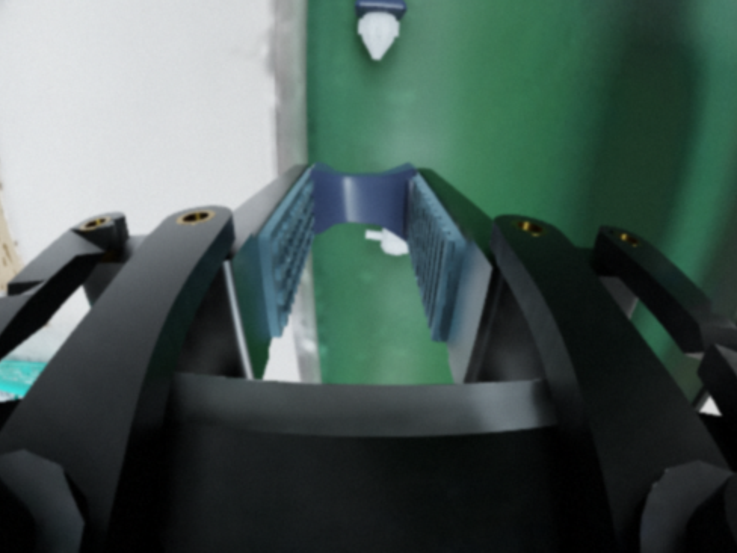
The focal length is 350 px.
Query: Of the spot at pixel (680, 440) and the spot at pixel (570, 15), which has the smaller depth?
Result: spot at pixel (680, 440)
Query: Of the spot at pixel (464, 207) and the spot at pixel (523, 108), which has the smaller depth?
Result: spot at pixel (464, 207)
Query: Of the spot at pixel (378, 251) and the spot at pixel (363, 389), which has the smaller depth?
Result: spot at pixel (363, 389)
Query: Report the depth value at the spot at pixel (408, 383). Answer in inches. A rough figure will do. Digits only.
Result: 9
